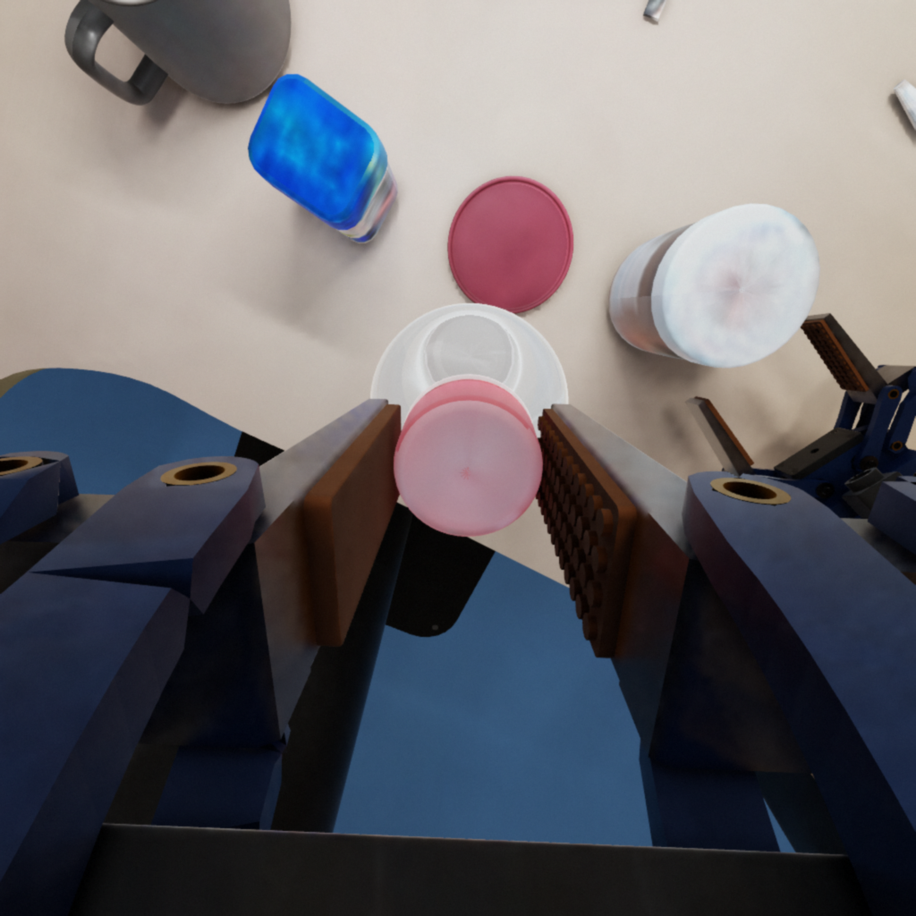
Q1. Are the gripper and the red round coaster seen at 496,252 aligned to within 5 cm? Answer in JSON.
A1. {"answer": false}

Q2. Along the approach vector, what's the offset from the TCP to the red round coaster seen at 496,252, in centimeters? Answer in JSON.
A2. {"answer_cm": 26.6}

